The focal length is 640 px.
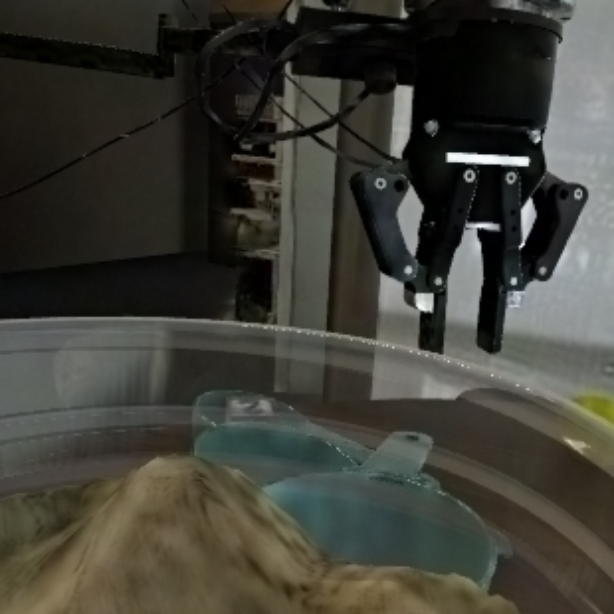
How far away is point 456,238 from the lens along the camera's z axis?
13.31 inches

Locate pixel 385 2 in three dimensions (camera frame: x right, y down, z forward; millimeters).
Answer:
(217, -765, 1705)

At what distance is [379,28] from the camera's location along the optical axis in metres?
0.325

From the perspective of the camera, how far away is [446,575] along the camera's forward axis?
89 mm

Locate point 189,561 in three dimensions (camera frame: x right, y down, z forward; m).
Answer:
(-0.014, 0.031, 0.079)

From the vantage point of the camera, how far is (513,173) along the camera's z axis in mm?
338

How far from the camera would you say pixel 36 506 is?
96 millimetres

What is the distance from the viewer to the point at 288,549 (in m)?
0.094

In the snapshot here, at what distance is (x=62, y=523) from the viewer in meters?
0.096

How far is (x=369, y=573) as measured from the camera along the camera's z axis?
89 mm

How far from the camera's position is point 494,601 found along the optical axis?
8.2 cm
